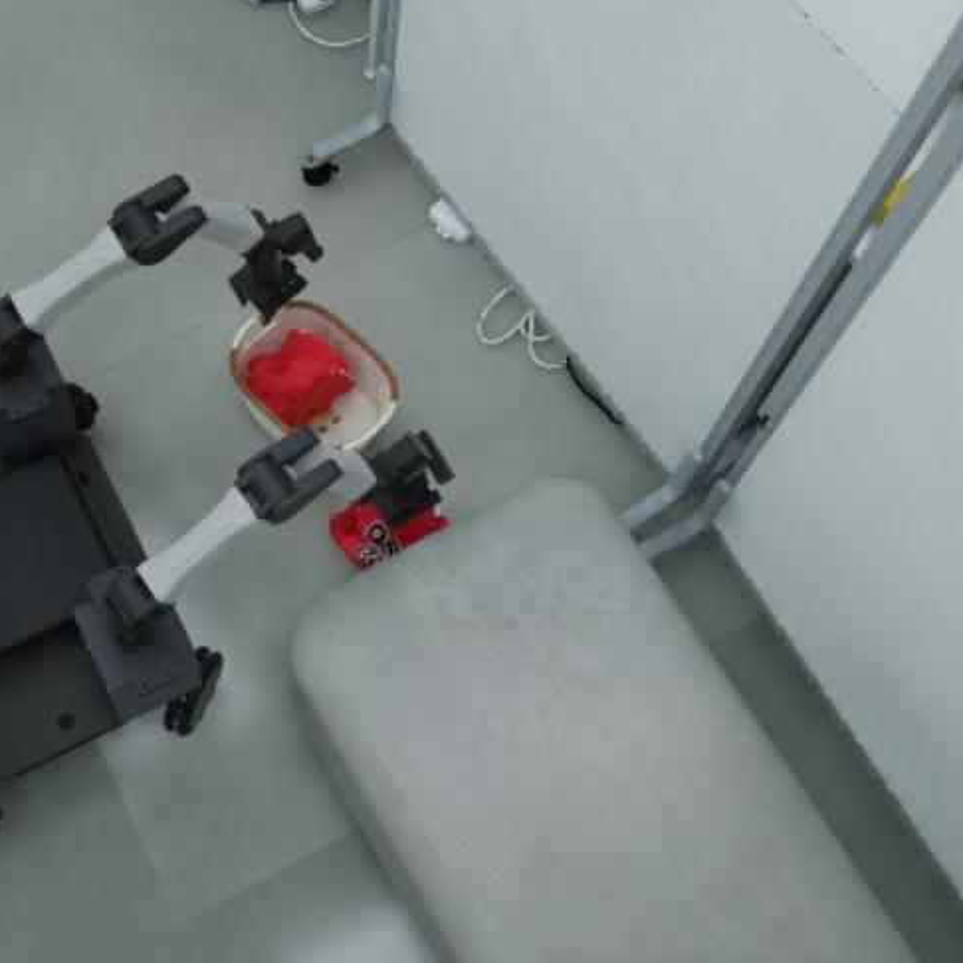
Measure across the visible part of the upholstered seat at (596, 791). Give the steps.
Physical span ≈ 59.9 cm
Edge pixels: (412, 915), (740, 696)
Span in the image = √((740 − 412)² + (915 − 696)²) = 394 px
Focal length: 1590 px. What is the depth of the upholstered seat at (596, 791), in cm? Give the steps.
Distance = focal length × physical span / span in the image = 1590 × 59.9 / 394 = 241.7 cm
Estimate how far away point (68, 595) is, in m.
2.572
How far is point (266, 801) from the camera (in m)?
2.691
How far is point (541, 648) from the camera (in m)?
2.441
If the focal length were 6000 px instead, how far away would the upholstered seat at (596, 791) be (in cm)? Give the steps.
Distance = focal length × physical span / span in the image = 6000 × 59.9 / 394 = 912.2 cm
